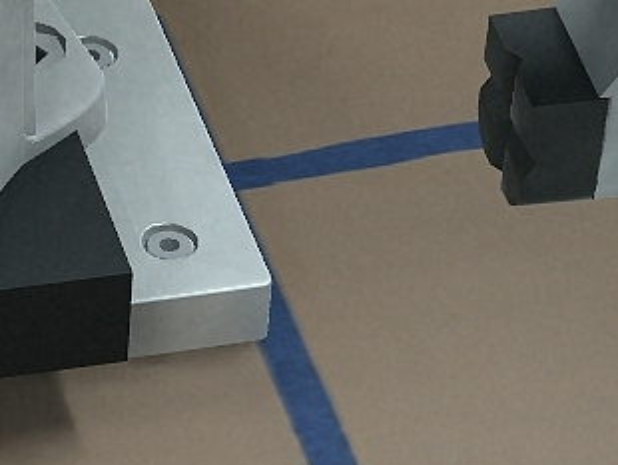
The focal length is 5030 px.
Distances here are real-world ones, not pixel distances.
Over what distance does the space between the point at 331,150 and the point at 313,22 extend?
4.6cm

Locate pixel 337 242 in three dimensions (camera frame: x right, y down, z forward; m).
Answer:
(0.006, 0.002, 1.067)

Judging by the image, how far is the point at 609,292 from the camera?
1.06m

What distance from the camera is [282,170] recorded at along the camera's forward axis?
1.08 metres

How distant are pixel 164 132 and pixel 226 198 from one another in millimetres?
25

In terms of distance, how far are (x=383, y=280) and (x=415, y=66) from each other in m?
0.07

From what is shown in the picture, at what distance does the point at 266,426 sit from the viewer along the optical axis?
102.0cm

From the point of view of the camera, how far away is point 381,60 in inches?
43.96

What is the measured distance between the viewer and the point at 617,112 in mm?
586

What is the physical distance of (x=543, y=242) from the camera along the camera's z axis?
3.515 ft

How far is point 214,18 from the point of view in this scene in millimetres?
1124

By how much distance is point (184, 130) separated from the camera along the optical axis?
106.8 cm

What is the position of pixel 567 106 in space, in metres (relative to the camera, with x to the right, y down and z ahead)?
(0.030, -0.015, 0.583)

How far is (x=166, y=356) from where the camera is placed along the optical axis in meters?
1.03

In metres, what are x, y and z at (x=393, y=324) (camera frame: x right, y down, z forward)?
(0.018, 0.019, 1.047)

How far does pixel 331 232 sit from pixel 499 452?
7.5 cm
